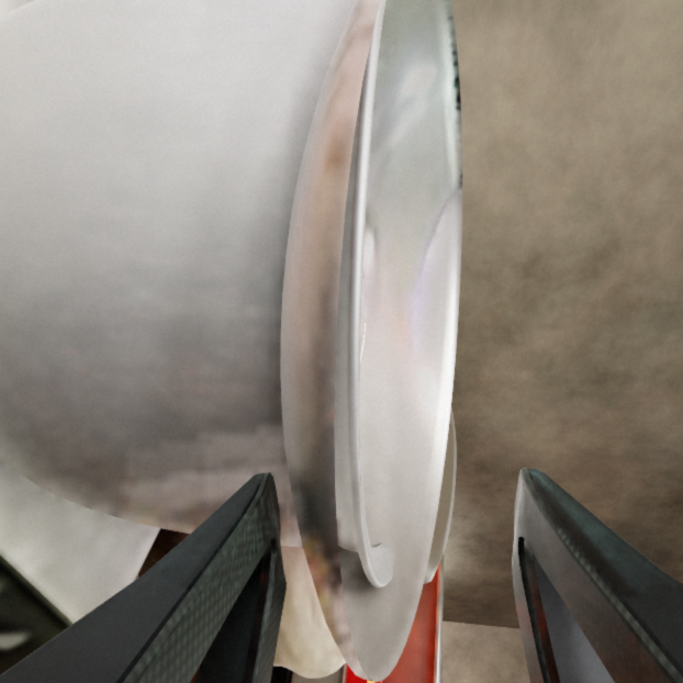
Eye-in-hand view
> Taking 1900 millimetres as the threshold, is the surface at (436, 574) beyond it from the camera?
no
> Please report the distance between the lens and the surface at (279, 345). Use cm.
The depth of the surface at (279, 345) is 11.2 centimetres.
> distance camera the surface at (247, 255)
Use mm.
The distance between the lens and the surface at (247, 255) is 110 millimetres.
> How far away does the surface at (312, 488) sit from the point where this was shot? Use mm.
The range from the camera to the surface at (312, 488) is 79 millimetres.
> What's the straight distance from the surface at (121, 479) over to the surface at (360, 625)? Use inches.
Straight-line distance, the surface at (121, 479) to the surface at (360, 625): 3.2 inches.
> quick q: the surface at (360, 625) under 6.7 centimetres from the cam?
no
